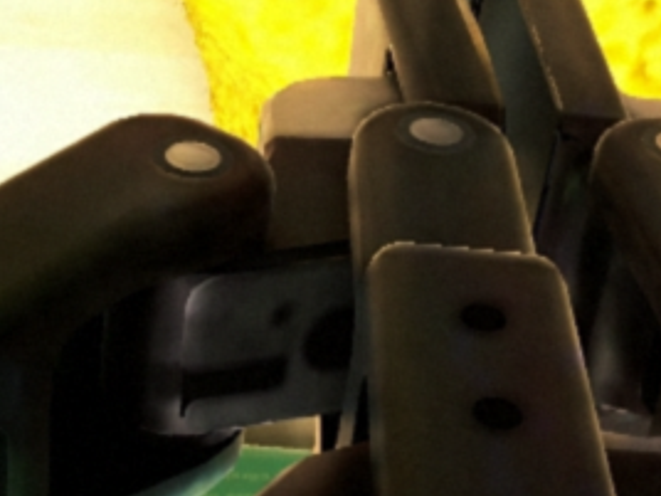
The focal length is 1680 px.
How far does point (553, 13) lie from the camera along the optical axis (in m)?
0.152

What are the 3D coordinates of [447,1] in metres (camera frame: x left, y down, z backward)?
(-0.010, -0.022, -0.152)

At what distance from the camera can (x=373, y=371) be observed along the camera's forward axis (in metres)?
0.098

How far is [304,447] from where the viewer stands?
0.392 meters

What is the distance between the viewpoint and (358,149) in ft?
0.407

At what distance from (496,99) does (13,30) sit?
0.207 m

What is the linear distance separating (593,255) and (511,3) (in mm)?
34

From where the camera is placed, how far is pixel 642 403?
134 mm

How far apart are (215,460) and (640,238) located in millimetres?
35

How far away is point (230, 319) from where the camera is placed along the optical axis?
0.394 ft

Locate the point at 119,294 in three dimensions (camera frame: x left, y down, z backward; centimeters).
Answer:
(1.4, 0.3, -11.0)

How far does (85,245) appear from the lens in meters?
0.107

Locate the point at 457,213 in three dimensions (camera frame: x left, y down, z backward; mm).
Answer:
(-9, -2, -116)

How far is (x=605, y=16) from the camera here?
28.1 cm

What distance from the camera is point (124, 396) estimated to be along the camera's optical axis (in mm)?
125
